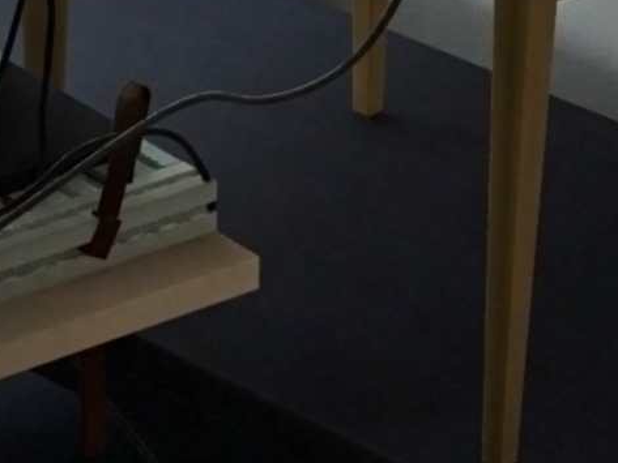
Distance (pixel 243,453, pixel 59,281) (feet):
2
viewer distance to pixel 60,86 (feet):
11
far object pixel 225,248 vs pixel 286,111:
pixel 286,111
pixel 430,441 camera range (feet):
10
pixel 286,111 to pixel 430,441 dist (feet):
2
